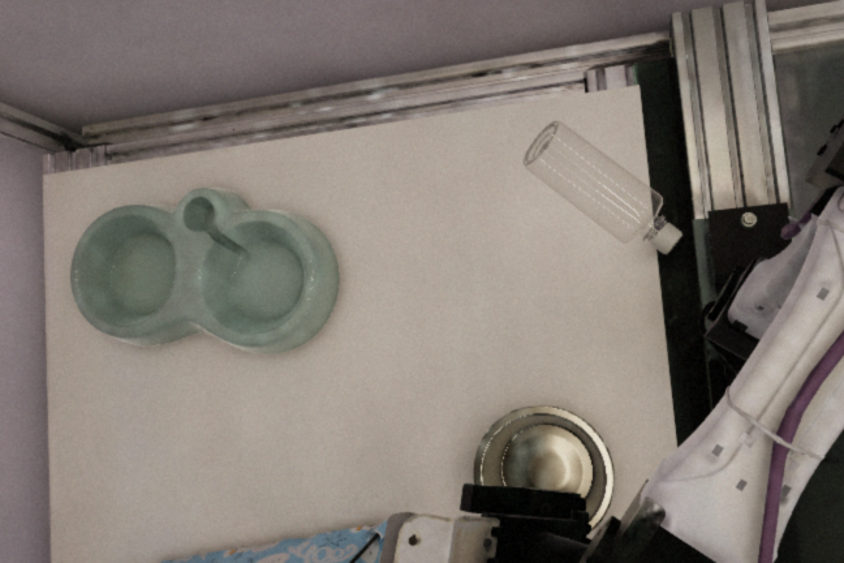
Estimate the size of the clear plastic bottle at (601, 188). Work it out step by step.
True size ≈ 14.8 cm
Opposite edges: (534, 139), (659, 232)
Apparent size = √((659 − 534)² + (232 − 139)²) = 156 px
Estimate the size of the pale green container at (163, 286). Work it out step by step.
True size ≈ 31.2 cm
Opposite edges: (71, 259), (339, 277)
Apparent size = √((339 − 71)² + (277 − 259)²) = 269 px
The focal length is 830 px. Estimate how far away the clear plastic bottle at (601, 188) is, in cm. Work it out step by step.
Depth = focal length × true size ÷ apparent size = 830 × 14.8 ÷ 156 = 78.7 cm
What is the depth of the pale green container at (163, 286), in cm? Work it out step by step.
Depth = focal length × true size ÷ apparent size = 830 × 31.2 ÷ 269 = 96.3 cm
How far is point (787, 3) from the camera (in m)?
0.838
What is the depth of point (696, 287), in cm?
82.5
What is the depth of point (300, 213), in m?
0.924
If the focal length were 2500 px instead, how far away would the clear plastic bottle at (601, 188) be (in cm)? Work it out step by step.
Depth = focal length × true size ÷ apparent size = 2500 × 14.8 ÷ 156 = 237.2 cm
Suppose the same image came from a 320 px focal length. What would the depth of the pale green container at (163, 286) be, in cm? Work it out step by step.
Depth = focal length × true size ÷ apparent size = 320 × 31.2 ÷ 269 = 37.1 cm
